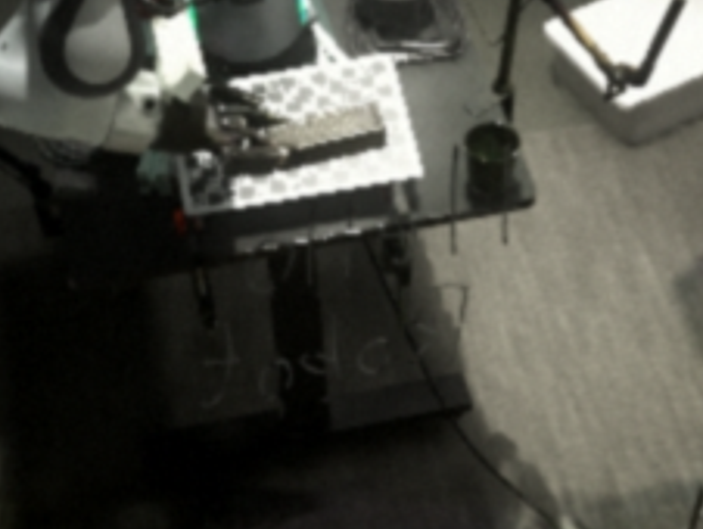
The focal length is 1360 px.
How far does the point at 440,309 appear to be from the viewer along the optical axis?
8.519ft

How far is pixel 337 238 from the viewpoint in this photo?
171.6 cm

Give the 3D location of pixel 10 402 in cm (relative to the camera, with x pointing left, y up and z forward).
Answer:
(63.1, -25.6, 250.0)

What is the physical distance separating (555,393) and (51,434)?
3.005 ft

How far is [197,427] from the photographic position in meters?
2.338

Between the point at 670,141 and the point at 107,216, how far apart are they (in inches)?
59.00

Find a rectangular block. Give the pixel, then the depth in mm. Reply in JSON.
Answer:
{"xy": [365, 135], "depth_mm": 1516}

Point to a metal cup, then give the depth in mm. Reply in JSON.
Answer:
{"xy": [483, 175], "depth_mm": 1717}

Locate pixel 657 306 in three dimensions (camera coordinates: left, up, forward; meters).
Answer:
(-0.578, -0.080, 2.577)

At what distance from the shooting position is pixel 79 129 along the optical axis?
4.600 ft

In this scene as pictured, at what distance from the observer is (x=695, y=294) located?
2.592 meters

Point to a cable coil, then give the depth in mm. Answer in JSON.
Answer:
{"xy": [452, 7], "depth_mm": 1979}

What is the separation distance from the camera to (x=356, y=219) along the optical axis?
5.671ft

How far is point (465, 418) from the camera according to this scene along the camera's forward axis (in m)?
2.430

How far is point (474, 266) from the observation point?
2.664 metres
